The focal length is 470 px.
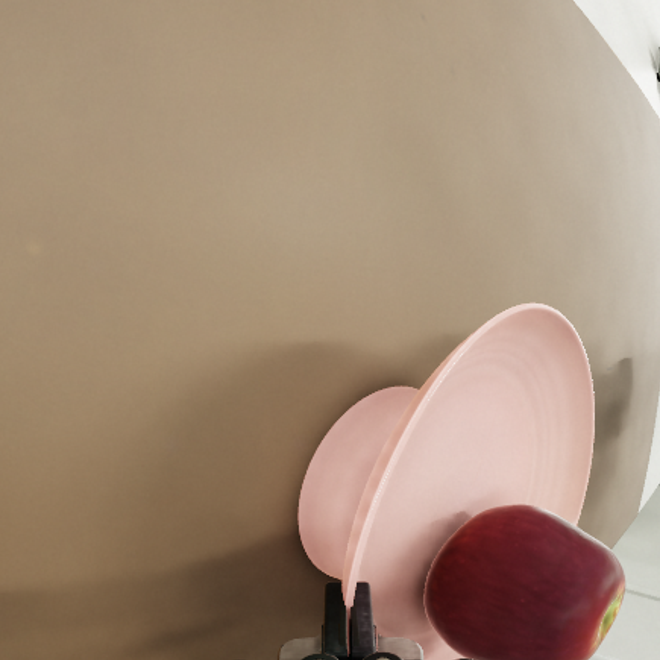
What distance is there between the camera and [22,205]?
0.14 meters

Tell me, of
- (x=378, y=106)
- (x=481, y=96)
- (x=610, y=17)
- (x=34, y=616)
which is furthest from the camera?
(x=610, y=17)

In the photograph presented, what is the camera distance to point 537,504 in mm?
253

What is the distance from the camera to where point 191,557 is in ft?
0.62

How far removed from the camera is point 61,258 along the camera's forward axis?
0.484 feet

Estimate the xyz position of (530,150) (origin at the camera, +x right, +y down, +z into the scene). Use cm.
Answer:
(16.4, -14.4, 34.2)

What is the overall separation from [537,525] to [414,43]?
269 mm

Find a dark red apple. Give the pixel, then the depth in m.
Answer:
[480,598], 0.158 m

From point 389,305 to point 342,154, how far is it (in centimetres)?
8.3

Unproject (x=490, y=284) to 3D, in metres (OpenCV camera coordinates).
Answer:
(0.111, -0.030, 0.313)

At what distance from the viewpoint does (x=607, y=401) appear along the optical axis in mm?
512

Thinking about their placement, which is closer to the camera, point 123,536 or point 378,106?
point 123,536

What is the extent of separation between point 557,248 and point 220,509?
13.58 inches

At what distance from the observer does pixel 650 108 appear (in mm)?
639

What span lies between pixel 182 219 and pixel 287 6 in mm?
120

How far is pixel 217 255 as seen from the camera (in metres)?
0.19

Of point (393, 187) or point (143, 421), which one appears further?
point (393, 187)

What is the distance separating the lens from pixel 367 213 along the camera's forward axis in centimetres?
23.5
